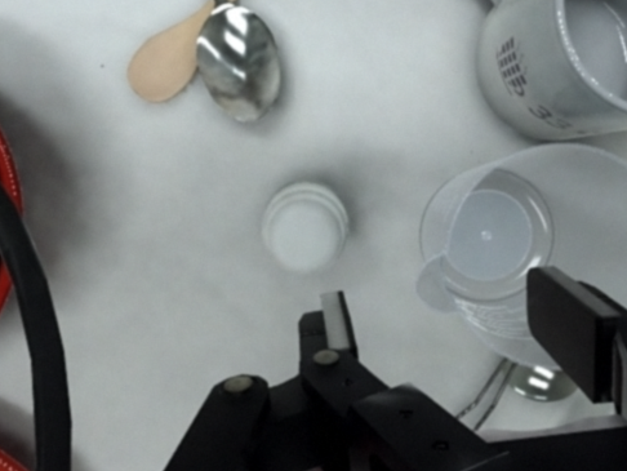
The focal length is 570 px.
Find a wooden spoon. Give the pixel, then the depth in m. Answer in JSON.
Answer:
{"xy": [159, 72], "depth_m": 0.278}

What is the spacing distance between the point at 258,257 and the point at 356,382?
18.3cm

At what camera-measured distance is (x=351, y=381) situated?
0.112 meters

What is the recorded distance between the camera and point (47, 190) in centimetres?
28.5

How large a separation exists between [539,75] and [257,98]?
0.125m

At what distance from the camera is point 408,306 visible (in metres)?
0.293

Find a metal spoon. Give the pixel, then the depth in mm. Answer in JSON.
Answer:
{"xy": [223, 53], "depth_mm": 277}

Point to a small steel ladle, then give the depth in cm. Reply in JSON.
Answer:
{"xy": [523, 385], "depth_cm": 29.6}

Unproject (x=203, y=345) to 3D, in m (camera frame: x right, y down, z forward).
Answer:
(-0.057, 0.056, 0.294)

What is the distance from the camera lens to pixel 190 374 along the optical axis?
295mm

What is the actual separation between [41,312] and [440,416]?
64mm

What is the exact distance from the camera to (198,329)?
0.293 meters

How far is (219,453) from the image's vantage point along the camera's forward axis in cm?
9.7

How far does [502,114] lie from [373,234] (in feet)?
0.282

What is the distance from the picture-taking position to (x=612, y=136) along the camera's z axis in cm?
28.6

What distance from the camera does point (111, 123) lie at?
0.927 ft

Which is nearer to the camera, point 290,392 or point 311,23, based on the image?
point 290,392

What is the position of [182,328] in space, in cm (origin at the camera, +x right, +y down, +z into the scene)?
(-6.8, 4.7, 29.3)
